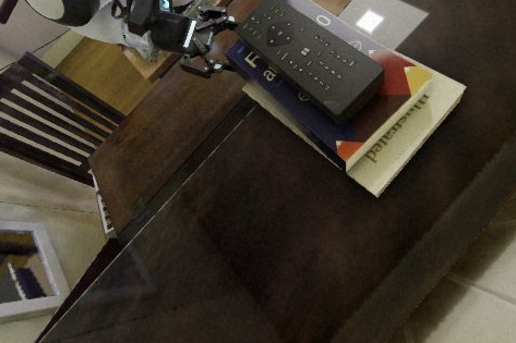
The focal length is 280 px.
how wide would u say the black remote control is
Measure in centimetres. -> 5.9 cm
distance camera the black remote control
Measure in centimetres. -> 28.0 cm, roughly.
